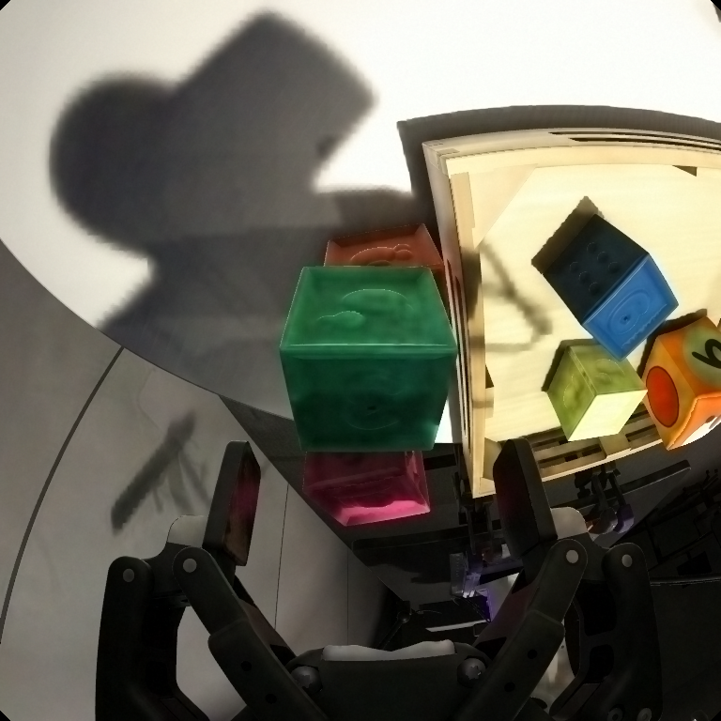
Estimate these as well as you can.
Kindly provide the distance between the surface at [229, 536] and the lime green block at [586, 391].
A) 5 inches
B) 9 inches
B
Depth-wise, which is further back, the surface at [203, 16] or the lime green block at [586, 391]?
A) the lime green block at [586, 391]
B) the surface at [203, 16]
A
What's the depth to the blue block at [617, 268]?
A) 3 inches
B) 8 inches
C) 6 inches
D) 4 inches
C
